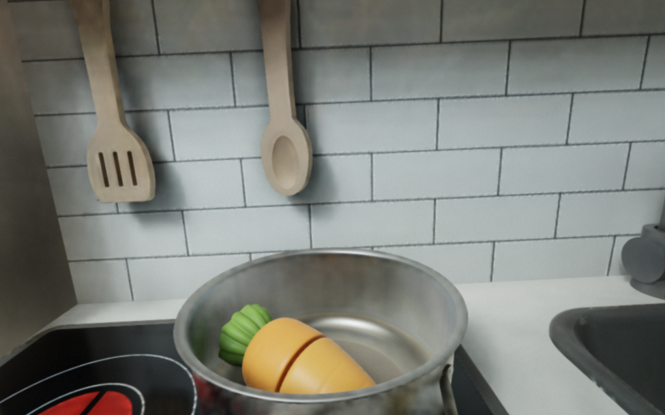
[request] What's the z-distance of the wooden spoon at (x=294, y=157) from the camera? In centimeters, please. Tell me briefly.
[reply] About 22.3 centimetres from the camera.
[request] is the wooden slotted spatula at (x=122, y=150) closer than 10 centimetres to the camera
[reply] No.
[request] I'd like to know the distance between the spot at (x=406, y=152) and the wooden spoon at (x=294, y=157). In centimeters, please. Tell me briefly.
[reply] About 8.6 centimetres apart.
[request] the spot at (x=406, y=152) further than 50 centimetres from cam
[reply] No.
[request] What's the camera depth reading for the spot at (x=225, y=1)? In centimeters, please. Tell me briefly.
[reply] I'd say 22.0 centimetres.
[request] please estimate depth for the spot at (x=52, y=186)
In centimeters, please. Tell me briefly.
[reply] I'd estimate 24.3 centimetres.
